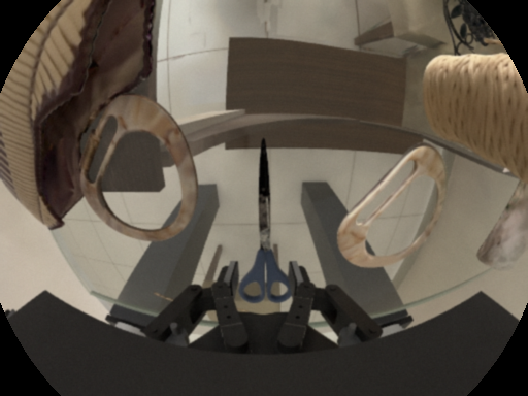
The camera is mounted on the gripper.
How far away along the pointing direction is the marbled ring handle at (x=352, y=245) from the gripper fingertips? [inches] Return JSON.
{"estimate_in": 1}
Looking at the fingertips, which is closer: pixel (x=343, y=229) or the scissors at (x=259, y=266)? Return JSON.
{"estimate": "scissors"}
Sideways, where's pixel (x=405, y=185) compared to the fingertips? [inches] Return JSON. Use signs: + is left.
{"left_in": -6}
